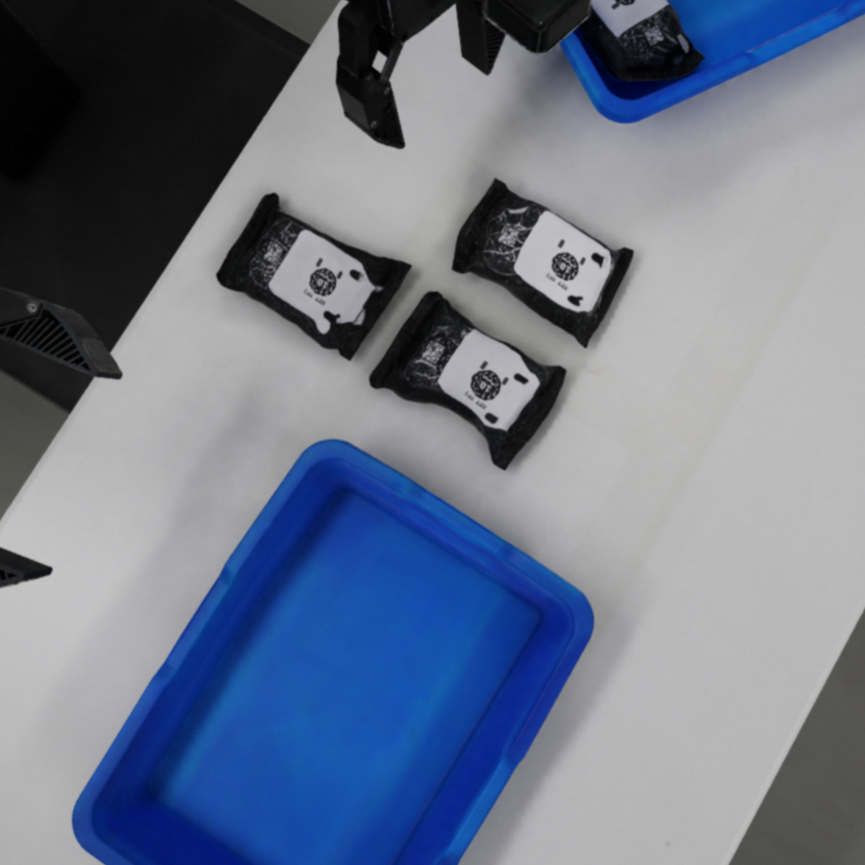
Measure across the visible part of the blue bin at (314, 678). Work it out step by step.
Physical size ≈ 24.2 cm
Edges: (185, 627), (487, 814)
Apparent size = √((487 − 185)² + (814 − 627)²) = 355 px
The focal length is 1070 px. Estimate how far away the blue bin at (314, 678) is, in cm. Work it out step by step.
Depth = focal length × physical size ÷ apparent size = 1070 × 24.2 ÷ 355 = 72.9 cm
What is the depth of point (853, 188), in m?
0.861
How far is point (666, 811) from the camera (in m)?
0.794
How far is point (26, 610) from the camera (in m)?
0.807
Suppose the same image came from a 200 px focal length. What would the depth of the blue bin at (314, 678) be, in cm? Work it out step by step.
Depth = focal length × physical size ÷ apparent size = 200 × 24.2 ÷ 355 = 13.6 cm
